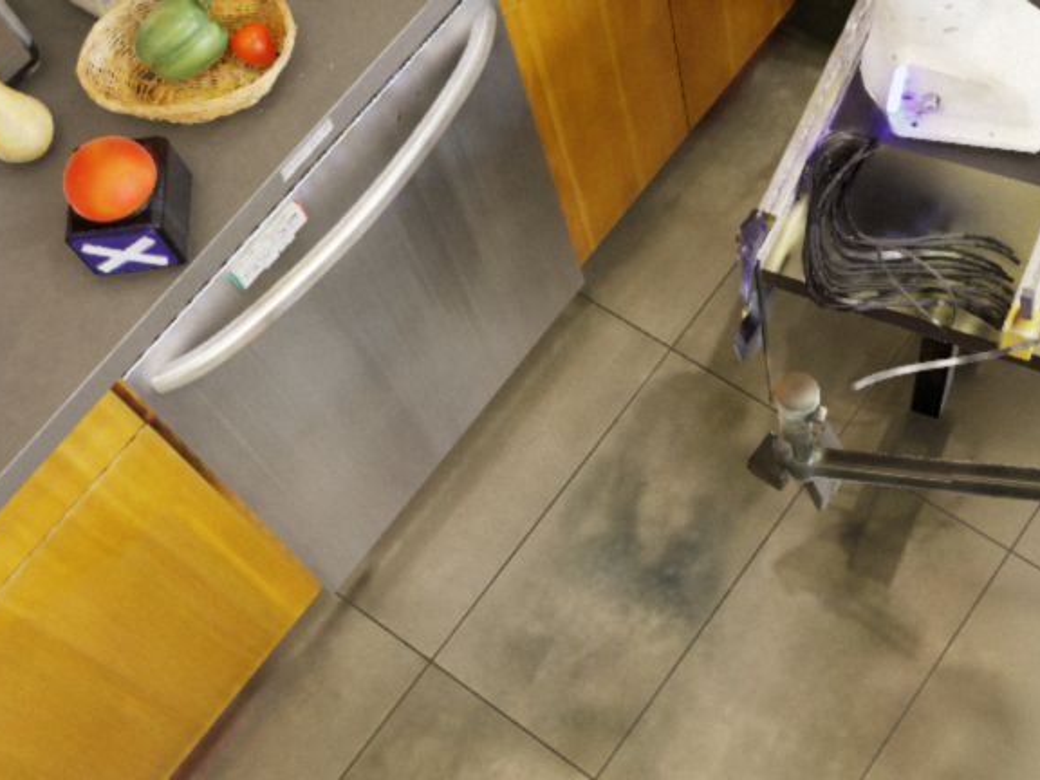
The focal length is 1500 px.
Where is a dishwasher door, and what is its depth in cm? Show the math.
Location: (423, 179)
Opposite edges: (223, 488), (539, 137)
Size in pixels = √((539 − 223)² + (488 − 137)²) = 472 px
Real size ≈ 59.2 cm
Depth = focal length × real size ÷ size in pixels = 1500 × 59.2 ÷ 472 = 188.1 cm
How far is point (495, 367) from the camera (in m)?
2.168
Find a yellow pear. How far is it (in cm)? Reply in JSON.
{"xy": [4, 112], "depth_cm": 150.6}
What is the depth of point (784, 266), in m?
1.494
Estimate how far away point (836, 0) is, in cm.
240.9
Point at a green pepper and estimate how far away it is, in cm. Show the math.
Location: (190, 29)
Opposite edges: (135, 40), (227, 40)
Size in pixels = 227 − 135 = 92 px
Real size ≈ 9.0 cm
Depth = focal length × real size ÷ size in pixels = 1500 × 9.0 ÷ 92 = 146.7 cm
